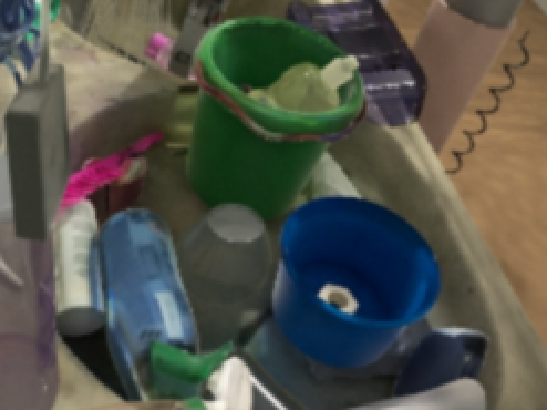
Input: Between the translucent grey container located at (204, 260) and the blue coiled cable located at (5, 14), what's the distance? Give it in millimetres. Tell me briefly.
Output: Approximately 310 millimeters.
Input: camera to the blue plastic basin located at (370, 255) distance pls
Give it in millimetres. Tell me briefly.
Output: Roughly 759 millimeters.
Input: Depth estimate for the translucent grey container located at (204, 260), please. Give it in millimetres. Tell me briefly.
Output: Roughly 696 millimeters from the viewpoint.
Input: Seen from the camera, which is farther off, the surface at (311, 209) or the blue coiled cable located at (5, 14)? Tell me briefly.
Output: The surface at (311, 209) is farther.
